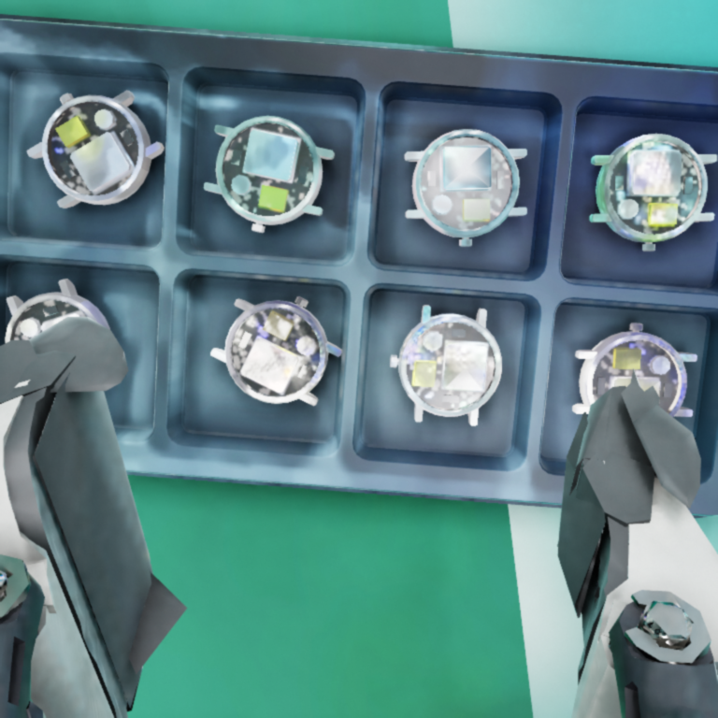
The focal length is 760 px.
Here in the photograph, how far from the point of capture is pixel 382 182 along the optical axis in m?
0.274

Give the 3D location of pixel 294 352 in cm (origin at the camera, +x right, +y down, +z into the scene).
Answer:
(-2.4, -0.2, 27.5)

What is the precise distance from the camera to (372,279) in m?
0.265

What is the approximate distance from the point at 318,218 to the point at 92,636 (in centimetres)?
19.6

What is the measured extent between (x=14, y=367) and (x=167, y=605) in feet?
0.167

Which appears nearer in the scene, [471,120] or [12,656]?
[12,656]

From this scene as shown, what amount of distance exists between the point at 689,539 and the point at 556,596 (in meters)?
0.210

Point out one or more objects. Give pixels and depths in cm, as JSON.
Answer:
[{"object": "watch case", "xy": [637, 197], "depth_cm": 26.7}]

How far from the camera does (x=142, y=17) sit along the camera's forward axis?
0.271 meters

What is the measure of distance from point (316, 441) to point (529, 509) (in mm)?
86

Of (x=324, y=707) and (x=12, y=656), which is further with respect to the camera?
(x=324, y=707)

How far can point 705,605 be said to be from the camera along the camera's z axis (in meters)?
0.091

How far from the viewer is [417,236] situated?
276 millimetres

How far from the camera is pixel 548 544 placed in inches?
11.48

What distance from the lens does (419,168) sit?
0.263 m

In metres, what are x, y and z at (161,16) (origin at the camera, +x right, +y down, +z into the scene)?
(-0.070, -0.122, 0.271)

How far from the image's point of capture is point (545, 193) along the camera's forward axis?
26.7cm

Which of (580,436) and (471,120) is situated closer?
(580,436)
